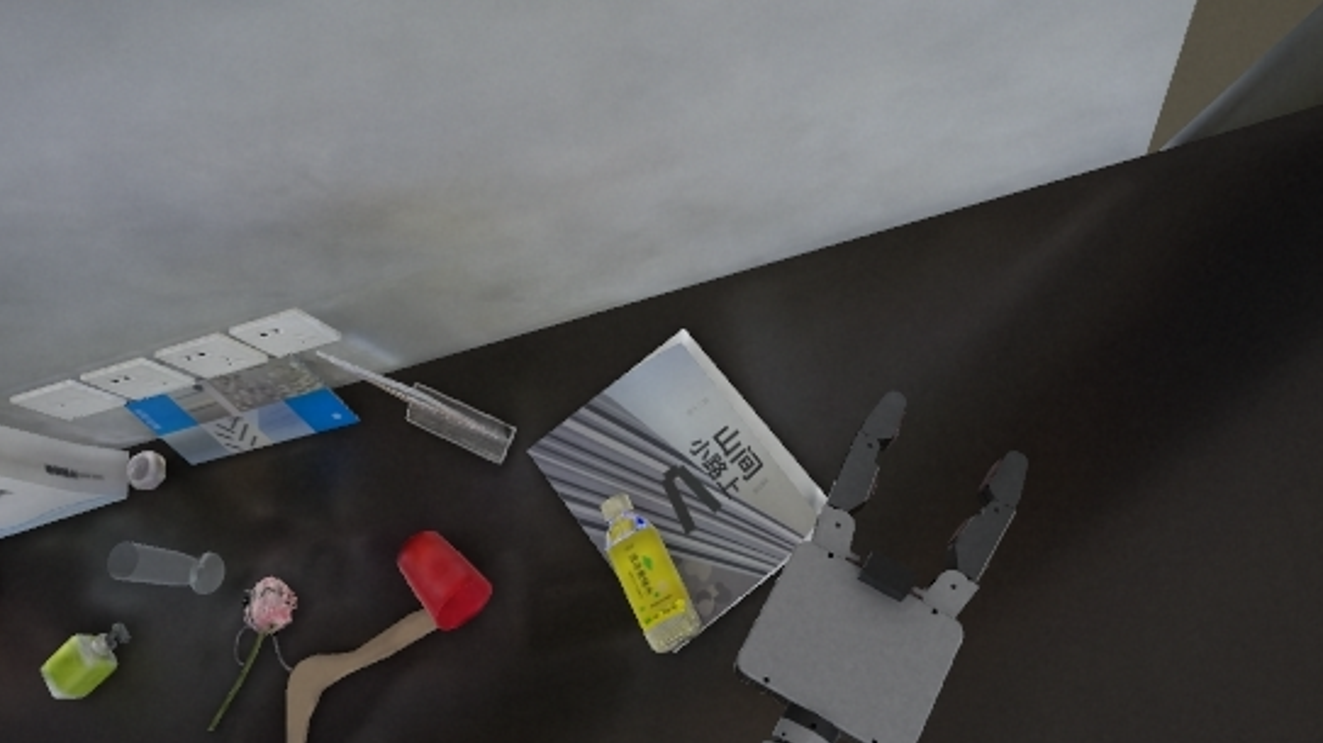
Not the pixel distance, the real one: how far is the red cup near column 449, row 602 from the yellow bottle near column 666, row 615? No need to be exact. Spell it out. Twenty-eight centimetres
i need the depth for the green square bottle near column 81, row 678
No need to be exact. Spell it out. One hundred twenty-five centimetres
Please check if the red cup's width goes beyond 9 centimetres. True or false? False
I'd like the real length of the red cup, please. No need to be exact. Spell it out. Twelve centimetres
